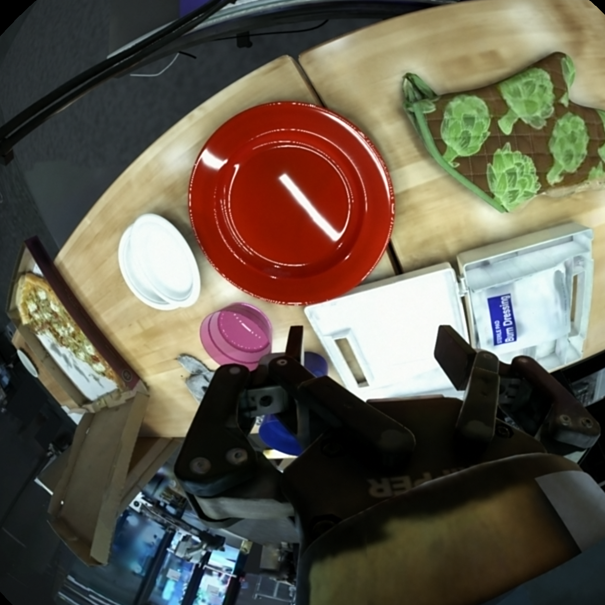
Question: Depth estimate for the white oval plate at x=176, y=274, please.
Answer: 40.7 cm

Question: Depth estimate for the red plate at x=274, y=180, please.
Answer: 33.1 cm

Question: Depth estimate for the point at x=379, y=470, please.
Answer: 6.4 cm

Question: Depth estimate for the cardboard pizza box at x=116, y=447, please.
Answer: 56.5 cm

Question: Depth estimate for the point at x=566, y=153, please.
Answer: 20.3 cm

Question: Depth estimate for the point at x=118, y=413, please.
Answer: 67.7 cm

